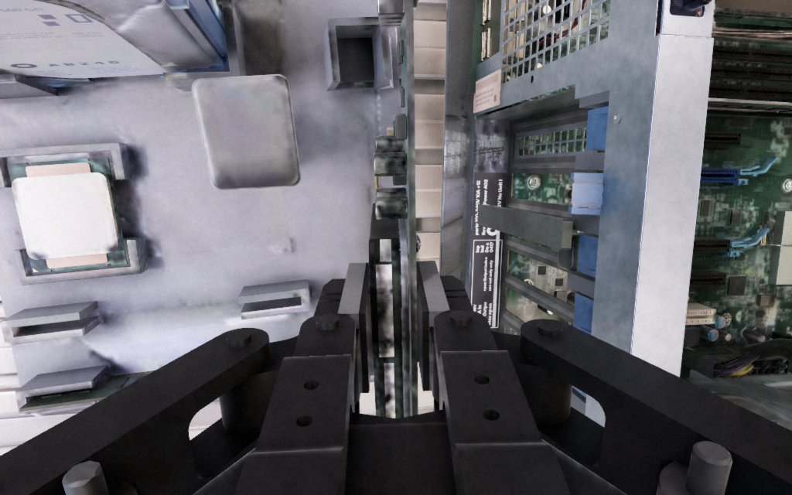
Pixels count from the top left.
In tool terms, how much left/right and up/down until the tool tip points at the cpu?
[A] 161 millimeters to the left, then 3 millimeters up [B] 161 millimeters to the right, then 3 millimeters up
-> A
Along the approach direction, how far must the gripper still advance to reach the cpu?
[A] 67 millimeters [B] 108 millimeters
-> B
